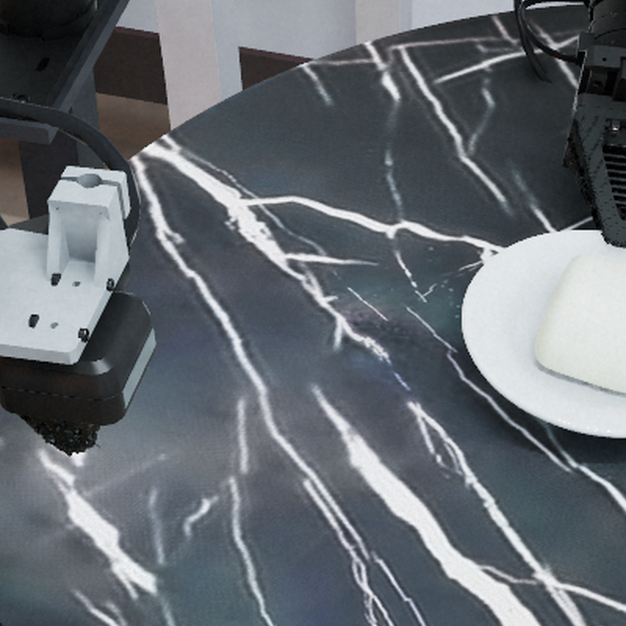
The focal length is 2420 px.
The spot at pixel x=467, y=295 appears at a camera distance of 1.3 meters.
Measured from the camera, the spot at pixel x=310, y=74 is 1.5 meters away.
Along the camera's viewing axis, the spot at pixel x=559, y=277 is 1.3 meters out.
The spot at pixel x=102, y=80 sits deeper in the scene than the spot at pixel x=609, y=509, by 1.5 meters.
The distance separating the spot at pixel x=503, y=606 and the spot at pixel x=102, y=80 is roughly 1.6 meters.
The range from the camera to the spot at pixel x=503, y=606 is 1.2 meters.
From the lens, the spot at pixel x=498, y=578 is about 1.2 meters away.
